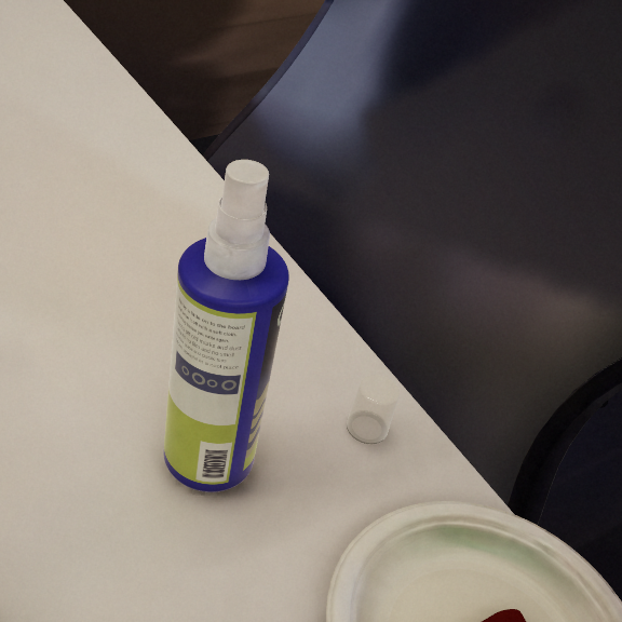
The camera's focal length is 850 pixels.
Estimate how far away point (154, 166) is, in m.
0.686
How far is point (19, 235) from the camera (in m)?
0.604
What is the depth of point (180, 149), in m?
0.709
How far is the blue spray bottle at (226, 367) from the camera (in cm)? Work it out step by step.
True span: about 4.9 cm
Opposite edges: (170, 360), (271, 373)
Span in pixels = sqrt((271 - 170)^2 + (373 - 360)^2) = 102 px
Depth = focal length * true span / span in pixels = 850 * 4.9 / 102 = 40.8 cm
